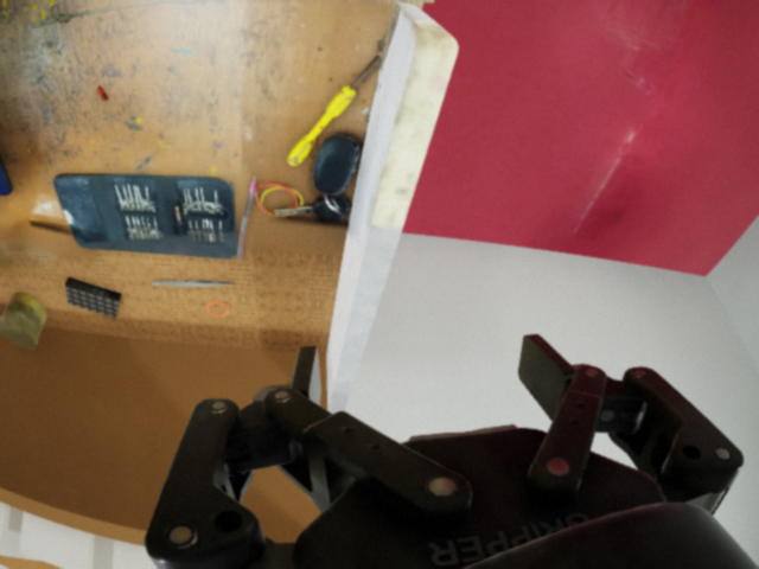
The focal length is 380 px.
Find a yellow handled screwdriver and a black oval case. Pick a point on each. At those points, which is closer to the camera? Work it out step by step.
Yellow handled screwdriver: pixel (339, 103), depth ≈ 27.6 cm
Black oval case: pixel (346, 154), depth ≈ 31.1 cm
Compare the depths: 27.6 < 31.1
Answer: yellow handled screwdriver
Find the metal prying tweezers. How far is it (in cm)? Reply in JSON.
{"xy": [165, 282], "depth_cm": 42.9}
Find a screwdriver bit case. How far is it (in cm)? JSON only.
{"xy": [83, 215], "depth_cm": 33.0}
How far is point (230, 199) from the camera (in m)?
0.35
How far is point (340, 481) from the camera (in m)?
0.09
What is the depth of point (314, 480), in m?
0.09
